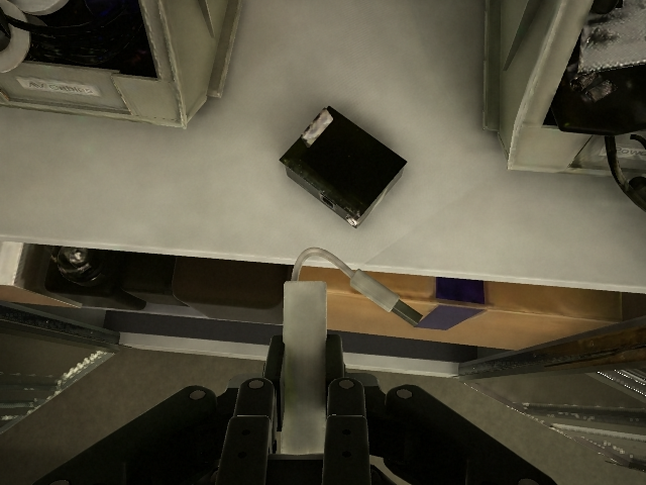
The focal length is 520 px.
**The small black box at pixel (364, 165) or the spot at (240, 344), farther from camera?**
the spot at (240, 344)

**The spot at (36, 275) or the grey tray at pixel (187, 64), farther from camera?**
the spot at (36, 275)

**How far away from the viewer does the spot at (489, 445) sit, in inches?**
5.5 in

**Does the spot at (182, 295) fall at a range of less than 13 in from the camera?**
no

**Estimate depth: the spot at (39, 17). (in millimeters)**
391 mm

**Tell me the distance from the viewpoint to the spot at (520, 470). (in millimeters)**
131 mm

